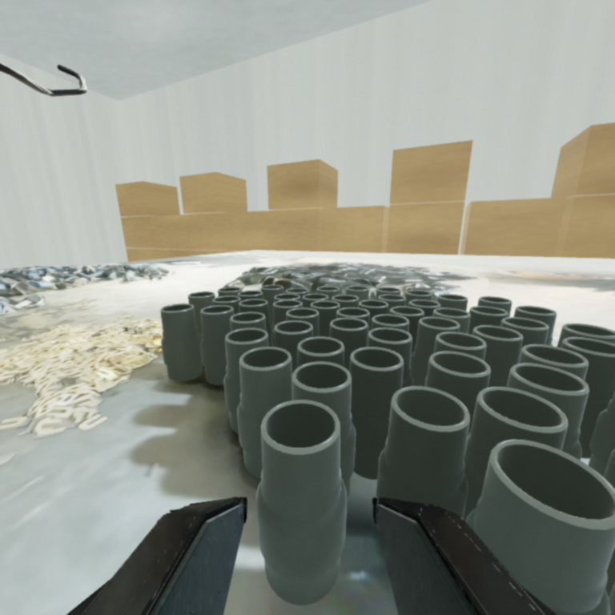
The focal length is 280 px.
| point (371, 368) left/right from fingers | 2.3cm right |
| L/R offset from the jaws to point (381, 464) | 2.3cm right |
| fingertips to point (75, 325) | 35.2cm |
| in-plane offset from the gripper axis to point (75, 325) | 25.8cm left / 6.0cm up |
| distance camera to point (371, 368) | 10.3cm |
